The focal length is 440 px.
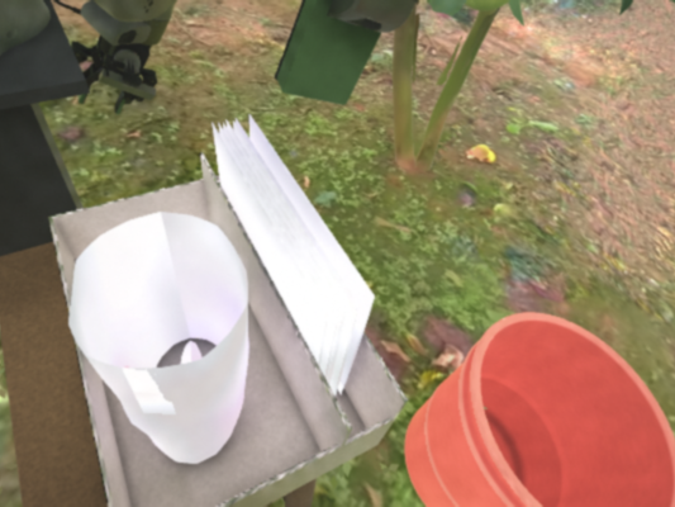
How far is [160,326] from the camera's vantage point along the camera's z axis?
1.083ft

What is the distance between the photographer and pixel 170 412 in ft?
0.749

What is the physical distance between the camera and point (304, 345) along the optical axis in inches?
11.10

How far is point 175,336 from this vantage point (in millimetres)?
354

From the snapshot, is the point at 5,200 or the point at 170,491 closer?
the point at 170,491

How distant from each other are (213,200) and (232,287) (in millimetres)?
142

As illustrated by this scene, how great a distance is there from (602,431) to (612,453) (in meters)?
0.030

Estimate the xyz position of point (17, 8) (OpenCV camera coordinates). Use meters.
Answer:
(-0.283, -0.217, 0.377)

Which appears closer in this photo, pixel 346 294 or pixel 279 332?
pixel 346 294

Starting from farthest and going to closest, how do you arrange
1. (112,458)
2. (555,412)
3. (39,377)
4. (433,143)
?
(433,143)
(555,412)
(39,377)
(112,458)

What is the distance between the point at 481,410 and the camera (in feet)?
1.689

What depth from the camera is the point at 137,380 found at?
0.200 m

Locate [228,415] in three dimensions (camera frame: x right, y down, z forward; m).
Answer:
(-0.071, 0.105, 0.285)

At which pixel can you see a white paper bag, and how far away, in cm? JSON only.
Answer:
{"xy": [142, 302], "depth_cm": 29.6}

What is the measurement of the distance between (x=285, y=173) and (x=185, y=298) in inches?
4.55

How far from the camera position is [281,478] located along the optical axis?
0.260m

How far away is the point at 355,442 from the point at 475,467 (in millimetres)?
320

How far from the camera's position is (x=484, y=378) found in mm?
749
